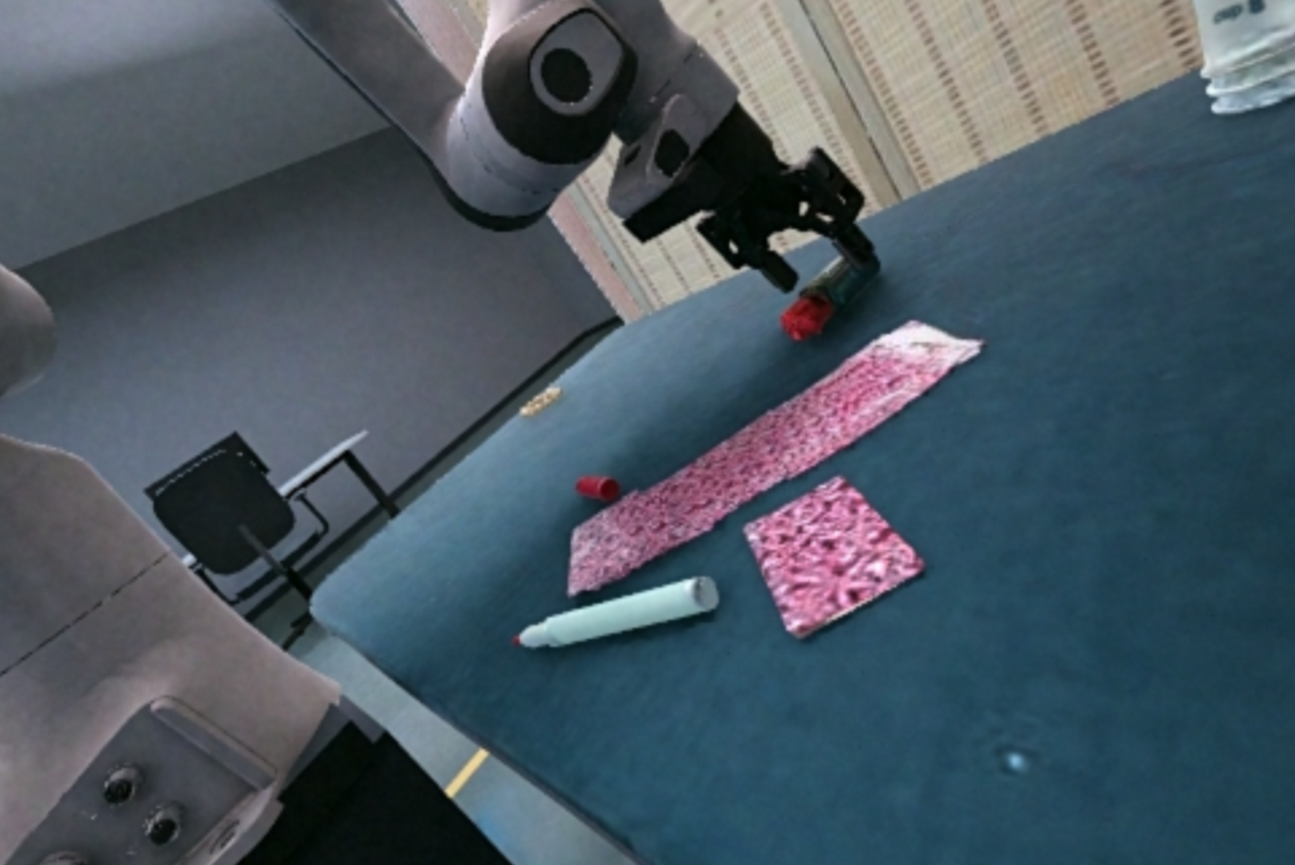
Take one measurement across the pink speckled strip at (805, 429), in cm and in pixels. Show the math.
Real size ≈ 6.5 cm
Opposite edges: (754, 460), (847, 405)
Size in pixels = √((847 − 754)² + (460 − 405)²) = 108 px
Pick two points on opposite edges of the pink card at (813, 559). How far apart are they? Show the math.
Real size ≈ 5.6 cm
Opposite edges: (767, 584), (885, 523)
Size in pixels = √((885 − 767)² + (584 − 523)²) = 133 px
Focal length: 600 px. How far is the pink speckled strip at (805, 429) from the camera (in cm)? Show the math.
Distance = focal length × real size / size in pixels = 600 × 6.5 / 108 = 36.1 cm
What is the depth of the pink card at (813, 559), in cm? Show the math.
Distance = focal length × real size / size in pixels = 600 × 5.6 / 133 = 25.3 cm
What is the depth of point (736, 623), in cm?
26.2
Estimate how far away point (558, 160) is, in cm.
38.1
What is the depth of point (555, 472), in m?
0.609
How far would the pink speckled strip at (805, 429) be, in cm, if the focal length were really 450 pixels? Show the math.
Distance = focal length × real size / size in pixels = 450 × 6.5 / 108 = 27.1 cm
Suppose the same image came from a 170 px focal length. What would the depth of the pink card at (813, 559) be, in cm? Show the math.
Distance = focal length × real size / size in pixels = 170 × 5.6 / 133 = 7.2 cm
